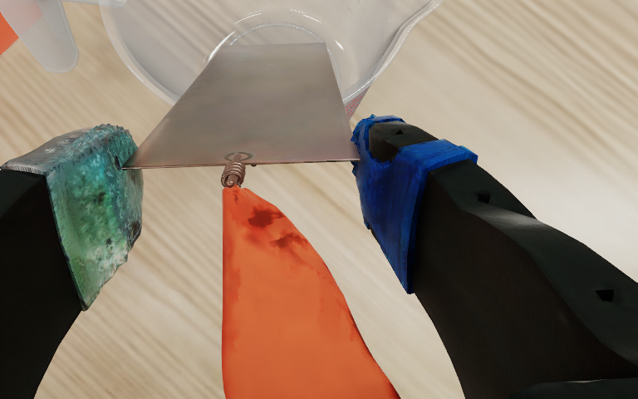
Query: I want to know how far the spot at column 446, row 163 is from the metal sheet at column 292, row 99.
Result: Around 70 mm
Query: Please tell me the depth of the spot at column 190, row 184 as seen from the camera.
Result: Around 244 mm
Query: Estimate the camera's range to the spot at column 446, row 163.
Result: Around 90 mm
